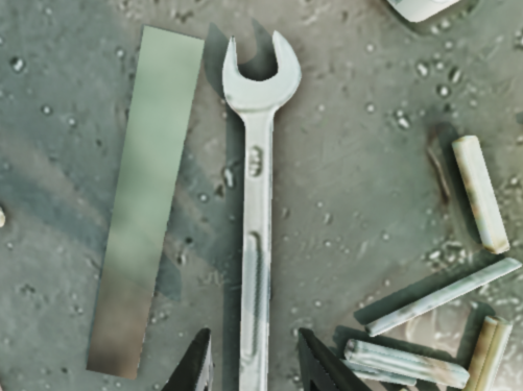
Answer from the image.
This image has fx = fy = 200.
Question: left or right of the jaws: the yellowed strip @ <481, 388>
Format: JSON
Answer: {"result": "right"}

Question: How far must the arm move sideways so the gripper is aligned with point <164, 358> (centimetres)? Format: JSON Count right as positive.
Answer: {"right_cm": -4.0}

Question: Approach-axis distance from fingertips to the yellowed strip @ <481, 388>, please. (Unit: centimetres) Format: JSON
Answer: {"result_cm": 0.5}

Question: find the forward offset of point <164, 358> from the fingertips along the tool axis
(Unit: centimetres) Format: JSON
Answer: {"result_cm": 1.1}

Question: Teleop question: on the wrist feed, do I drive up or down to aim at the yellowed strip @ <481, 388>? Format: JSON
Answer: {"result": "down"}

